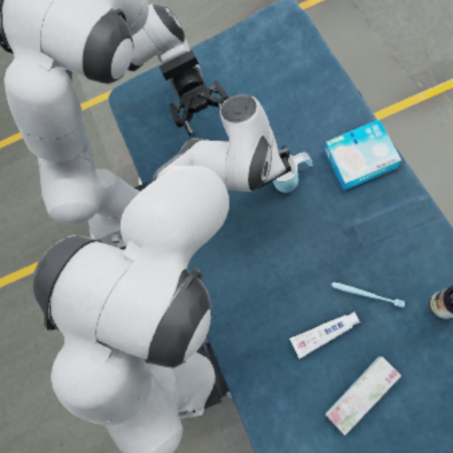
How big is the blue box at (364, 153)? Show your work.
True size ~ 17.2 cm
Edges: (332, 167), (392, 142)
Apparent size = sqrt((392 - 332)**2 + (167 - 142)**2) = 65 px
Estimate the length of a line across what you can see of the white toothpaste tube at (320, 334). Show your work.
True size ~ 15.7 cm
Edges: (294, 348), (349, 321)
Apparent size = sqrt((349 - 294)**2 + (348 - 321)**2) = 61 px
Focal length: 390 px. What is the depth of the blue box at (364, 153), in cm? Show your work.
Depth = focal length * true size / apparent size = 390 * 17.2 / 65 = 103.2 cm
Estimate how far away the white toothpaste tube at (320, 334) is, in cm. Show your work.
Depth = focal length * true size / apparent size = 390 * 15.7 / 61 = 100.4 cm
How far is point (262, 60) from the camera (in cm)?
126.7
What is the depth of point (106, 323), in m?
0.435
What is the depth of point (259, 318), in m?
1.055
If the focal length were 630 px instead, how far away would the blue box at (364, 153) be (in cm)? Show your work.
Depth = focal length * true size / apparent size = 630 * 17.2 / 65 = 166.7 cm
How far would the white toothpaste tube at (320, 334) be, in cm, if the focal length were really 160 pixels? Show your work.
Depth = focal length * true size / apparent size = 160 * 15.7 / 61 = 41.2 cm
